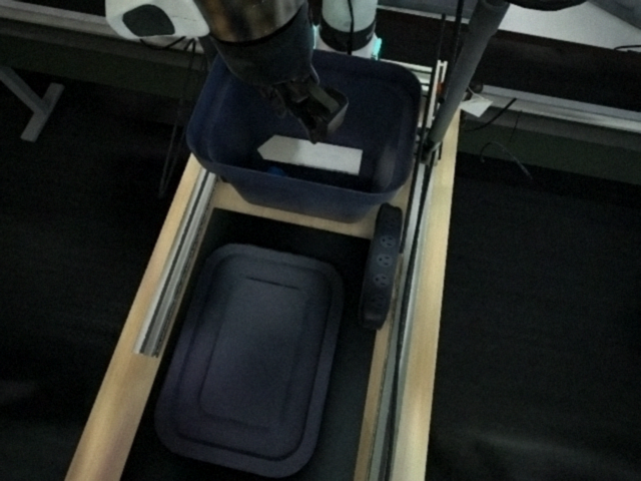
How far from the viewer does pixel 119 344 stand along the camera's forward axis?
734 mm

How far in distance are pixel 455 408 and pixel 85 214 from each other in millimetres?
1672

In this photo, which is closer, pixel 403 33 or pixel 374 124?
pixel 374 124

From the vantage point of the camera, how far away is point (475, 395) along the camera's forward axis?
140.7cm

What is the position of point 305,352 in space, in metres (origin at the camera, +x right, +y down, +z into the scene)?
(-0.027, 0.208, 0.708)

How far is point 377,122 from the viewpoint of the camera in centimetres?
80.1

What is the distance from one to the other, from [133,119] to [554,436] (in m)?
2.177

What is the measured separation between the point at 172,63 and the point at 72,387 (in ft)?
3.905

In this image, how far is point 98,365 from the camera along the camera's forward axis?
1.412m

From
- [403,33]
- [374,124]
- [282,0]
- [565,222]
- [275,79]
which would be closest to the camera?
[282,0]

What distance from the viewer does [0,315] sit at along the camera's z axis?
1465mm

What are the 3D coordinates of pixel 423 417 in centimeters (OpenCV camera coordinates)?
(18.9, 32.6, 70.1)

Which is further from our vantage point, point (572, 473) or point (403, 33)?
point (403, 33)

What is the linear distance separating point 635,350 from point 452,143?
1.255 m

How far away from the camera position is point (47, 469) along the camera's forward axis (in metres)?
1.295

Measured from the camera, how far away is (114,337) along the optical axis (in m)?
1.447

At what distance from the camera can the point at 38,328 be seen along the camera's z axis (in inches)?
57.17
